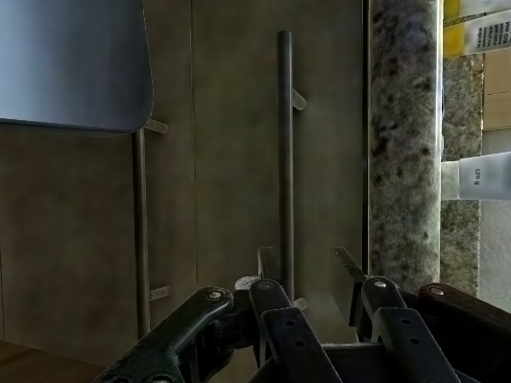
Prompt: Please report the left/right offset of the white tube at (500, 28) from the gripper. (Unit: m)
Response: right 0.266 metres

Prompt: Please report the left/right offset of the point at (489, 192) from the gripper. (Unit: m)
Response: right 0.196 metres

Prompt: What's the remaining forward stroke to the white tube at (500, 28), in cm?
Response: 28.8 centimetres

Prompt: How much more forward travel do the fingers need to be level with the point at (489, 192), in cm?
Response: 14.7 centimetres

